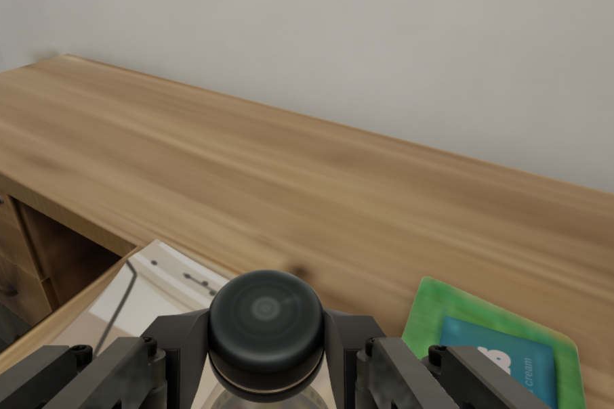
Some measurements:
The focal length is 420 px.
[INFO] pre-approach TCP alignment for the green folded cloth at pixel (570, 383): right 9.8 inches; down 4.5 inches
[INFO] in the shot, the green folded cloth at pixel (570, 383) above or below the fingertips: below
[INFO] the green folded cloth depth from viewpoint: 13.9 inches
